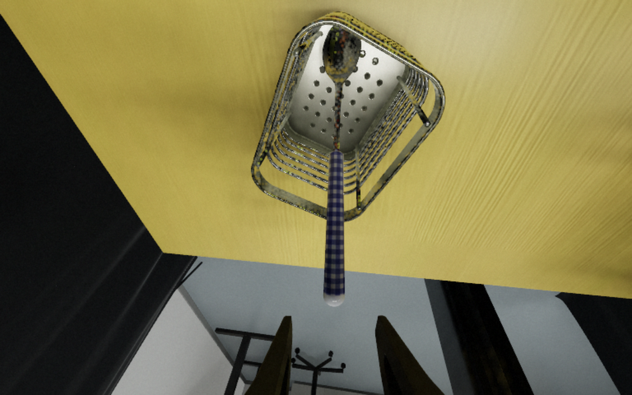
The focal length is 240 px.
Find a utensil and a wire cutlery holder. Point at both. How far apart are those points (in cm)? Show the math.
Utensil: at (339, 67), depth ≈ 16.7 cm
Wire cutlery holder: at (379, 60), depth ≈ 17.7 cm
Gap across the image ≈ 3.3 cm
Depth gap = 17.7 - 16.7 = 1.0 cm
Total distance = sqrt(gap across the image^2 + depth gap^2) = sqrt(3.3^2 + 1.0^2) = 3.4 cm
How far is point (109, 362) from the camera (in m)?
0.965
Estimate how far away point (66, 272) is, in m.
0.717
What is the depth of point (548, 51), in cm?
17.0
